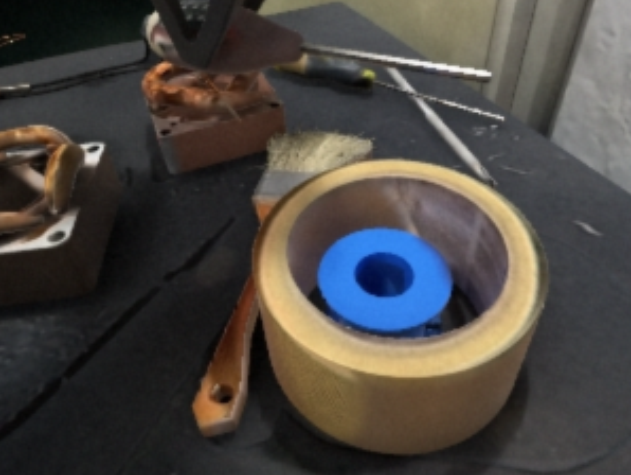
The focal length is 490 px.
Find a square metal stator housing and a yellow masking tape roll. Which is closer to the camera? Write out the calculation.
Square metal stator housing: at (34, 208), depth ≈ 21.1 cm
Yellow masking tape roll: at (350, 386), depth ≈ 14.6 cm
Comparison: 14.6 < 21.1
Closer to the camera: yellow masking tape roll
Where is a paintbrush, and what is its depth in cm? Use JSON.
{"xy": [221, 370], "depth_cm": 18.6}
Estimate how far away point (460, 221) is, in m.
0.203
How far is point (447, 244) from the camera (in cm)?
21.6
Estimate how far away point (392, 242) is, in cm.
19.8
